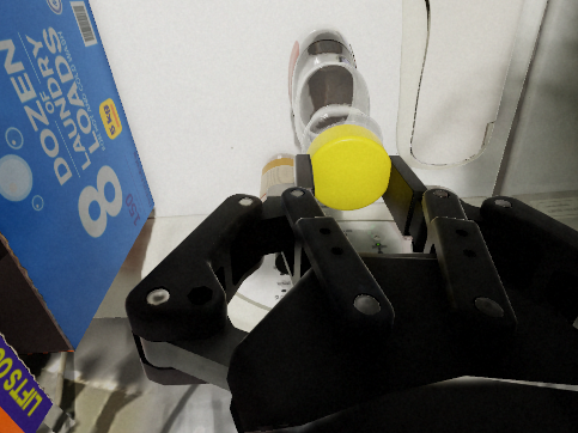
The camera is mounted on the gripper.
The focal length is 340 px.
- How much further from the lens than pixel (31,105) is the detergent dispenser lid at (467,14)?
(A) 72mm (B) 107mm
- B
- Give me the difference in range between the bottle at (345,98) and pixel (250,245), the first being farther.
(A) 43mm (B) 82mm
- B
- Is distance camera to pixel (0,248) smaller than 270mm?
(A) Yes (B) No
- B
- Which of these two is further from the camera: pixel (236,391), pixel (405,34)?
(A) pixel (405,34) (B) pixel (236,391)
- A
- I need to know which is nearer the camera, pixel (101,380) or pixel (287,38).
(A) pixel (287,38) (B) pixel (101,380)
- A
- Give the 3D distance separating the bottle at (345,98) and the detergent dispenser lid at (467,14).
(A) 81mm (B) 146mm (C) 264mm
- C
